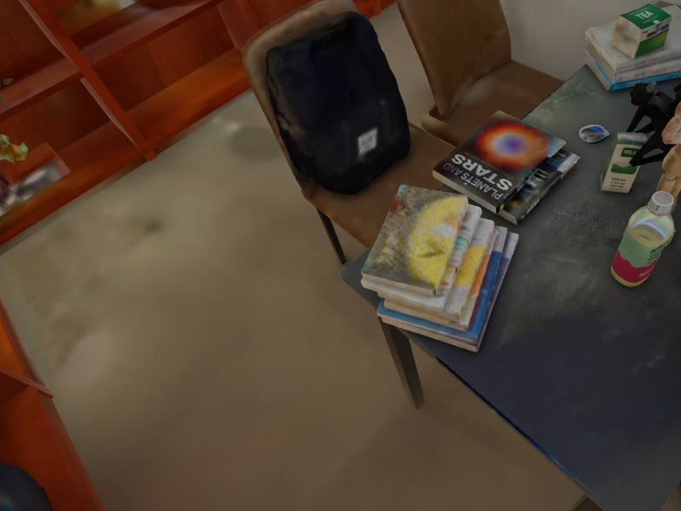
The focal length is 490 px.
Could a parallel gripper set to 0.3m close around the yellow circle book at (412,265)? Yep
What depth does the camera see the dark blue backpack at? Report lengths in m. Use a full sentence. By my estimate, the dark blue backpack is 1.360m from the camera.
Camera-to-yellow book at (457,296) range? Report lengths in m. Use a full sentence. The camera sees the yellow book at (457,296) at a depth of 0.800m.
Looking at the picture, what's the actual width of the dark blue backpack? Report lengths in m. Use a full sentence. The estimated width of the dark blue backpack is 0.356m.
